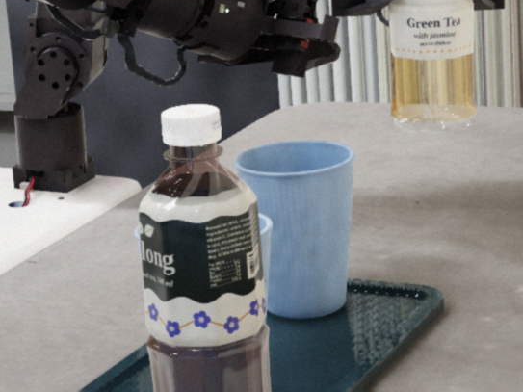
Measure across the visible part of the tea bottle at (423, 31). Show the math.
Physical size ≈ 6.1 cm
Edges: (390, 32), (473, 30)
Size in the image = √((473 − 390)² + (32 − 30)²) = 83 px
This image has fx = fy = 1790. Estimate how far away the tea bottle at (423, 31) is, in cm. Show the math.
Depth = focal length × physical size / size in the image = 1790 × 6.1 / 83 = 131.6 cm
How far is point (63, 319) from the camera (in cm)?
126.5
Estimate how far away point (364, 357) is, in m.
1.138
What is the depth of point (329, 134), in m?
1.716
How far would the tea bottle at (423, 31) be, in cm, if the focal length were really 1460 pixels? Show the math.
Depth = focal length × physical size / size in the image = 1460 × 6.1 / 83 = 107.3 cm
